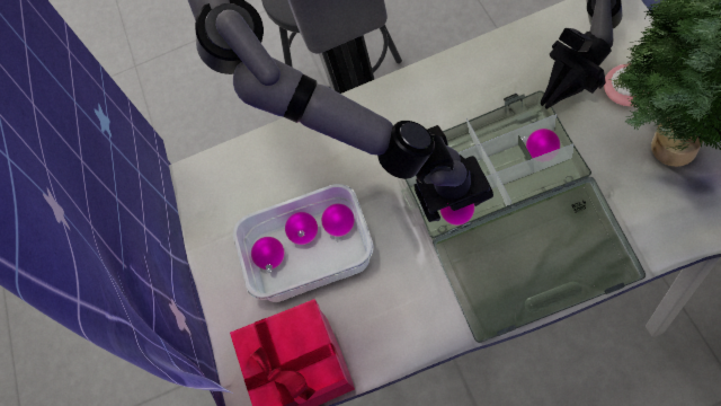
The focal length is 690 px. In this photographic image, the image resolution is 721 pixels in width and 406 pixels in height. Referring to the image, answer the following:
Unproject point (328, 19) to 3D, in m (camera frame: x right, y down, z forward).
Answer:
(-0.059, -0.339, 1.288)

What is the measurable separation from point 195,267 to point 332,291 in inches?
10.45

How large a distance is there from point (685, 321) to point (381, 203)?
40.08 inches

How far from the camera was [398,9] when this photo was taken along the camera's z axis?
2.446 m

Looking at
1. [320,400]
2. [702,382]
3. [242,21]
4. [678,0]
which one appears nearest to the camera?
[242,21]

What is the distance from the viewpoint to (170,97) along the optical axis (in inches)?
96.29

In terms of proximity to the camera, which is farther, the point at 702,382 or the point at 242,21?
the point at 702,382

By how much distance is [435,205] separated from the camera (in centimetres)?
108.4

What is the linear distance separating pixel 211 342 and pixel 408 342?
1.123 feet

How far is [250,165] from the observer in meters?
1.353

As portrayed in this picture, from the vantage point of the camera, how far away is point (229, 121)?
2354 mm

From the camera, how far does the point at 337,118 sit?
3.024 ft

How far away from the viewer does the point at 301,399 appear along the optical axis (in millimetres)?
1047

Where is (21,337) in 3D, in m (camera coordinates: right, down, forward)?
(-1.033, 0.411, 2.121)

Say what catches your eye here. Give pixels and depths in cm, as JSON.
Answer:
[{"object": "magenta ornament ball", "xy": [332, 223], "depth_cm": 120.3}, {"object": "red gift box", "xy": [310, 367], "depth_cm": 105.7}]

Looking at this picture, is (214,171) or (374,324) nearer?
(374,324)

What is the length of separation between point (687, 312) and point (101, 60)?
2135mm

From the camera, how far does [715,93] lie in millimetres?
954
